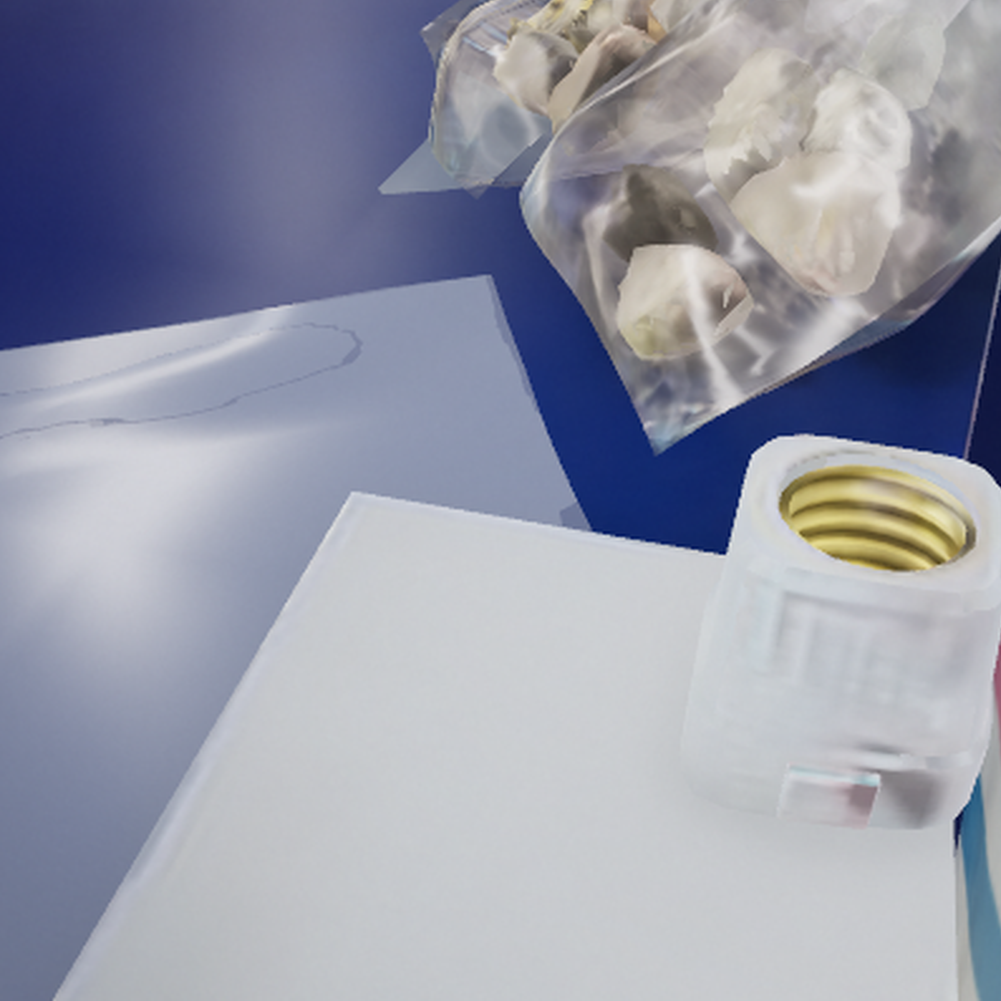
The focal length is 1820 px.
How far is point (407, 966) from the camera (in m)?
0.24
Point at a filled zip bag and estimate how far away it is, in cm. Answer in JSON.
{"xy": [742, 248], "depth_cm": 33.9}
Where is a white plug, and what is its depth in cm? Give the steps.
Location: (881, 561)
Edge pixels: (821, 824), (884, 446)
Size in pixels = √((884 − 821)² + (824 − 446)²) = 383 px
Actual size ≈ 5.5 cm
Distance = focal length × actual size ÷ size in pixels = 1820 × 5.5 ÷ 383 = 26.1 cm
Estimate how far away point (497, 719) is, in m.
0.27
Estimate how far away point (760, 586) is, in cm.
24.0
